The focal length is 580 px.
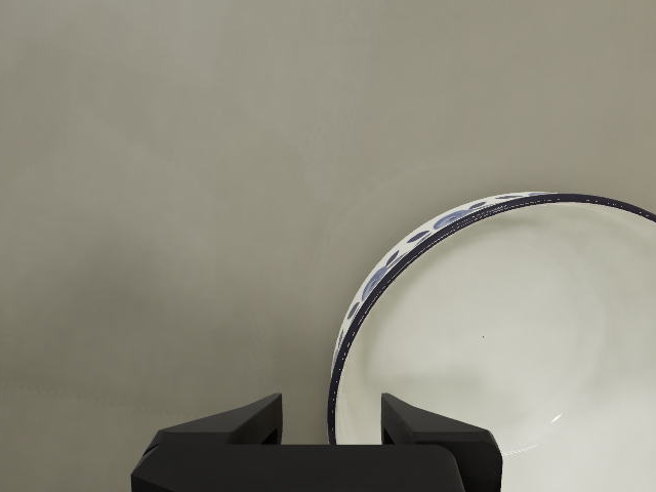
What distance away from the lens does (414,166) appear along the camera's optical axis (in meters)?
0.25

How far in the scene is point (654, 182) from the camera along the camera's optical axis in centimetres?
26.0

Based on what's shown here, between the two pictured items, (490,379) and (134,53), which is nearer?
(134,53)

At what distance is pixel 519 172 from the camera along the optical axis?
0.832 feet

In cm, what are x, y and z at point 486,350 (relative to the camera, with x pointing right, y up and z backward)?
(7.3, -4.8, -26.9)

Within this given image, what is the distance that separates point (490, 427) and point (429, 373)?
0.04 meters

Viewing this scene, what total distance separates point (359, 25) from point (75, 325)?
173mm

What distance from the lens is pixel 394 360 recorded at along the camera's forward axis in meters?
0.26

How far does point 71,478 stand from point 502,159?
24.3 centimetres

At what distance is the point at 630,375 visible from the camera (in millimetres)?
255

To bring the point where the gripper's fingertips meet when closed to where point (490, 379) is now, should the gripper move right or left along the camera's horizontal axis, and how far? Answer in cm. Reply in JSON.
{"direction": "right", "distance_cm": 7.5}

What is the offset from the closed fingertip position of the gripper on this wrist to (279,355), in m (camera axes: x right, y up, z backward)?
(-0.023, 0.010, -0.054)

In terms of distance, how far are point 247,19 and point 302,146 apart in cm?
5.3

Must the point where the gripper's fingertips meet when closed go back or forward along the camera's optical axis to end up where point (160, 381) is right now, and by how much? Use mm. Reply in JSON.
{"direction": "forward", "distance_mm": 53}

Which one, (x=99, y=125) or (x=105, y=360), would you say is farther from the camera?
(x=105, y=360)

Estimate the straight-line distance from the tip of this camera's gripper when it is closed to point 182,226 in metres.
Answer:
0.10

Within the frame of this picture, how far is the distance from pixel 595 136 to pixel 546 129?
0.02m

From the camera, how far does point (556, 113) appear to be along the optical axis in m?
0.25

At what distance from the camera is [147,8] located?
225mm

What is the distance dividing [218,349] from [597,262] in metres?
0.17

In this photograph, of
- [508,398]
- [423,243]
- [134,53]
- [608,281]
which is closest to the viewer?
[423,243]

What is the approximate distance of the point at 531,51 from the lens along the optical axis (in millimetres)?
241

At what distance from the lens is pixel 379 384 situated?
0.26 metres

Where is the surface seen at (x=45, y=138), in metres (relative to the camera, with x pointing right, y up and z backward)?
(-0.111, 0.042, -0.234)

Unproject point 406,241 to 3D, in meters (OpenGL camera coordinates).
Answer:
(0.028, 0.002, -0.207)

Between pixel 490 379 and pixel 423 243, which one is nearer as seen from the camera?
pixel 423 243

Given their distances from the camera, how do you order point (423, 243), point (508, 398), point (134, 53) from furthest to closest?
1. point (508, 398)
2. point (134, 53)
3. point (423, 243)
